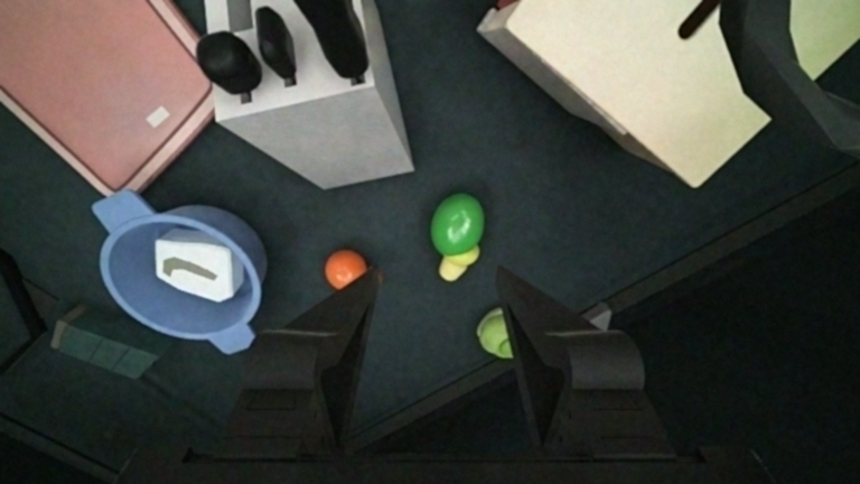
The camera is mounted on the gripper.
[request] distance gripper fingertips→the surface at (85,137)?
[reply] Distance is 29.3 centimetres.
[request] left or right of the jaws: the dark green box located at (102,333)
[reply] The answer is left.
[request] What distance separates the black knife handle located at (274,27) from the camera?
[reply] Roughly 15.2 centimetres from the viewpoint.
